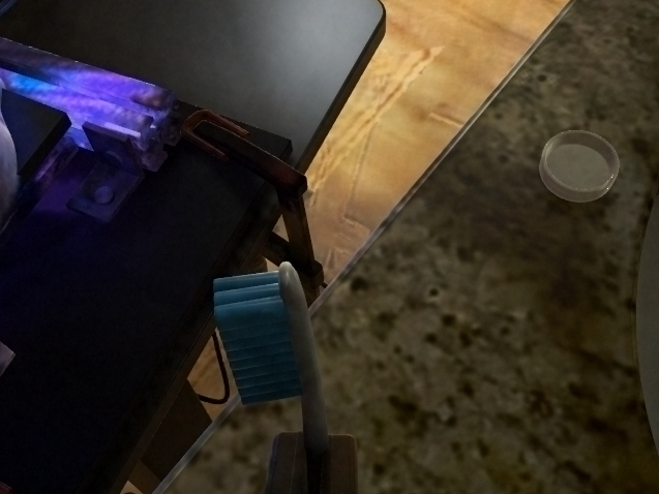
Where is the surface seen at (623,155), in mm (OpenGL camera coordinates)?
(146, 45, -396)

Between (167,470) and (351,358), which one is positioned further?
(167,470)

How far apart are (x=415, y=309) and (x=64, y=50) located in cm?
38.0

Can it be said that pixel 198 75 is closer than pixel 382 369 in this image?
No

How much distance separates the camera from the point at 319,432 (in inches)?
5.64

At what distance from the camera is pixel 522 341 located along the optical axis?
1.154 ft

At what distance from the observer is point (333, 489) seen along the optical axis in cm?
13.4

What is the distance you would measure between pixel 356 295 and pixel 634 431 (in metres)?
0.131

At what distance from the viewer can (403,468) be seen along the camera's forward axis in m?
0.328

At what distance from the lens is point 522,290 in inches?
14.32

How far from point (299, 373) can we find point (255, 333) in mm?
12

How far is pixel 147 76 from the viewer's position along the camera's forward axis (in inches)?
23.07

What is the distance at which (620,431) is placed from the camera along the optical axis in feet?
1.085

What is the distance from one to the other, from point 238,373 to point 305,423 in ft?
0.074

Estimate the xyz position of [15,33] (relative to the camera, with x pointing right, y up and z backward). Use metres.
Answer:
(-0.238, 0.162, -0.614)

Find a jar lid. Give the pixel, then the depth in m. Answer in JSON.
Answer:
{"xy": [585, 158], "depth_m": 0.393}

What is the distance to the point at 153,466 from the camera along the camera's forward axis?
26.79 inches

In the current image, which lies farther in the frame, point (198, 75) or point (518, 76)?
point (198, 75)
